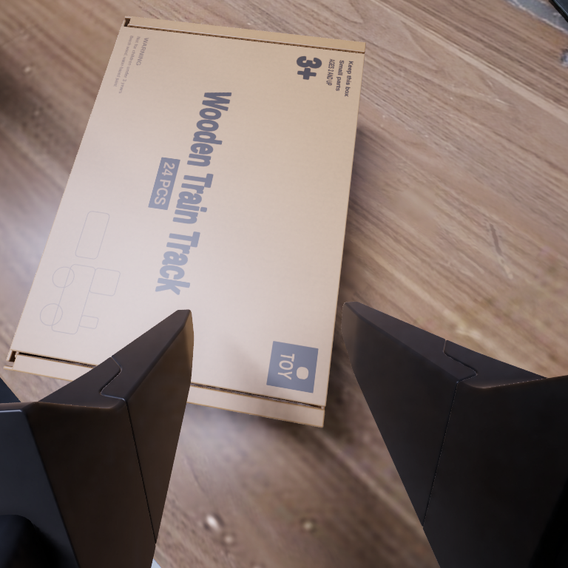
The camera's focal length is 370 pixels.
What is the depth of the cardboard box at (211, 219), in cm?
18.1
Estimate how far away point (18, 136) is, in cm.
27.3
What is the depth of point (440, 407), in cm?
6.8
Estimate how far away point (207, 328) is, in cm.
16.6
